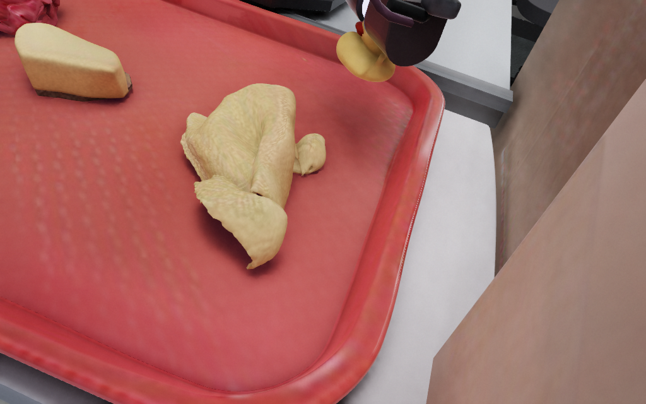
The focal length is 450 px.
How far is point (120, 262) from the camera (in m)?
0.177
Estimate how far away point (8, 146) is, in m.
0.209
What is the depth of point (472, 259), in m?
0.231
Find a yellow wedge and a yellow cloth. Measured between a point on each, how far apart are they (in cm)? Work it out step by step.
Yellow wedge: at (50, 53), depth ≈ 22.7 cm
Yellow cloth: at (248, 132), depth ≈ 21.5 cm
Gap in the image plane ≈ 11.0 cm
Depth gap = 22.7 - 21.5 = 1.2 cm
Distance = √(gap in the image plane² + depth gap²) = √(11.0² + 1.2²) = 11.1 cm
